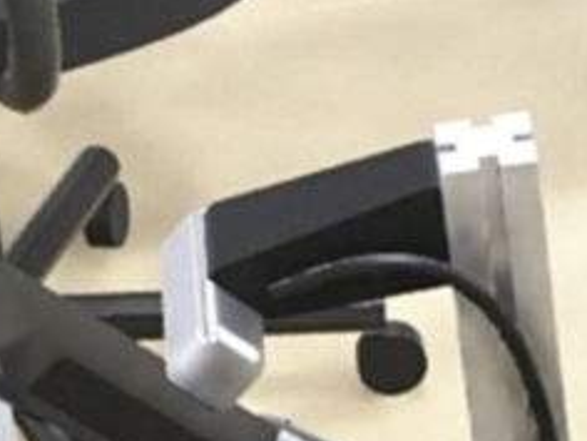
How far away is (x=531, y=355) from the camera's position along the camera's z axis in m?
1.357

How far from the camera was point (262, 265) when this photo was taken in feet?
4.424

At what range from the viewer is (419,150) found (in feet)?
4.477

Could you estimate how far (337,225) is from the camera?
134.5cm

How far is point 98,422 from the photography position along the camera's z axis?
5.406 feet

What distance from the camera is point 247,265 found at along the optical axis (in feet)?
4.422

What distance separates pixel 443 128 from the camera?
4.476ft
